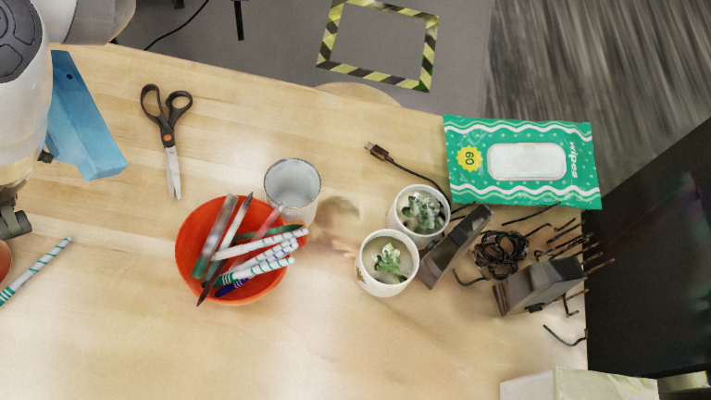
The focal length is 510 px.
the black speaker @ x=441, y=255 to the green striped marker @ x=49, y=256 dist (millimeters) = 500
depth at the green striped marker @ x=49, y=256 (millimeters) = 655
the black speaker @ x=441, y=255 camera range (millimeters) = 623
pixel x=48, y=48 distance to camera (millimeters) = 337
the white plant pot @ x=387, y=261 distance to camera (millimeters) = 676
